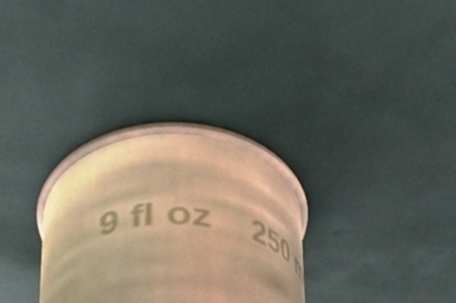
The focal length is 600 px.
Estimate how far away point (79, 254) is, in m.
0.13
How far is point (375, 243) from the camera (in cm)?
17.9
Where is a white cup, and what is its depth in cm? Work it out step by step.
Location: (176, 234)
Opposite edges: (40, 297), (304, 297)
Span in the image = 304 − 40 = 264 px
Real span ≈ 5.9 cm
Depth = focal length × real span ÷ span in the image = 600 × 5.9 ÷ 264 = 13.4 cm
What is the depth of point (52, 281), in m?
0.14
